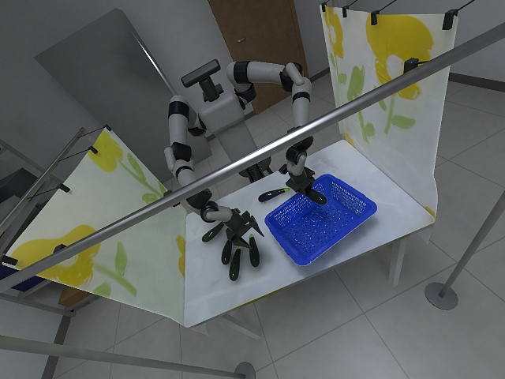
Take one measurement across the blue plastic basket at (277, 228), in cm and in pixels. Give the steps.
True span ~ 36.9 cm
Edges: (280, 245), (354, 188)
Span in the image = sqrt((354 - 280)**2 + (245 - 188)**2) = 93 px
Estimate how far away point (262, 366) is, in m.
1.272
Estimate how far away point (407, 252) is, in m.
1.368
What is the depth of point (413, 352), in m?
1.071
